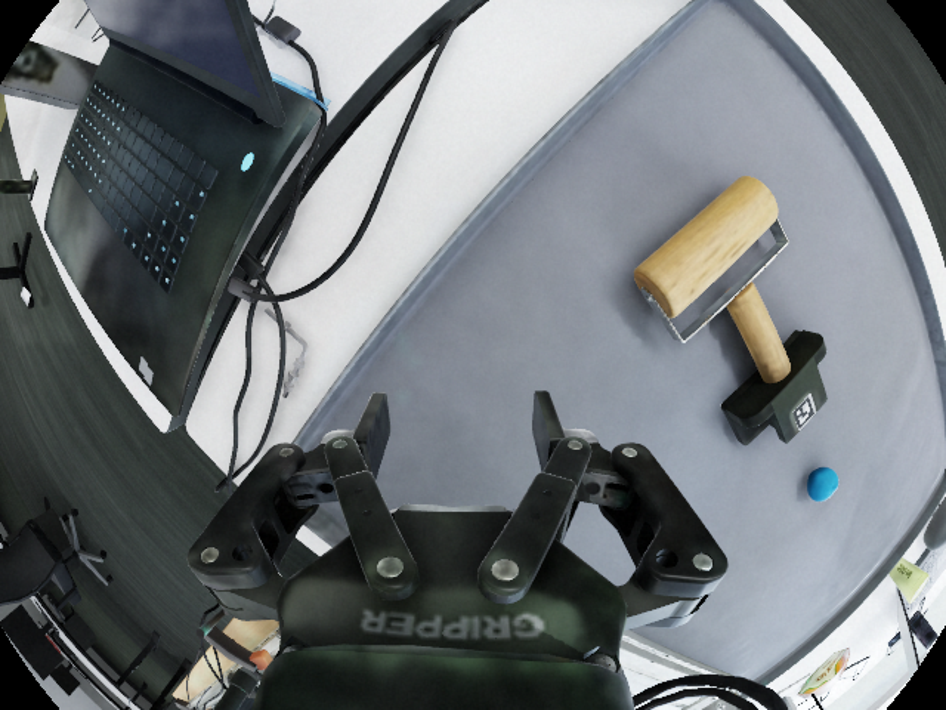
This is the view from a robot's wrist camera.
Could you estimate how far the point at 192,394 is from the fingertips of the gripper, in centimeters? 30.2 centimeters
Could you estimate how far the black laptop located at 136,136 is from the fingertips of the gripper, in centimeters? 38.0 centimeters
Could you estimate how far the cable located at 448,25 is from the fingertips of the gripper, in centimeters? 27.6 centimeters
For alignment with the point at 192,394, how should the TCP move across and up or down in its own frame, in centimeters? left 27.3 centimeters and down 6.6 centimeters
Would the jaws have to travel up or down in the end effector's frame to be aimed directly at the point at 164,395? down
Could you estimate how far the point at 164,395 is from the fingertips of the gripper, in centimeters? 28.9 centimeters
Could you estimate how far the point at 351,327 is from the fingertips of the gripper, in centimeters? 13.5 centimeters
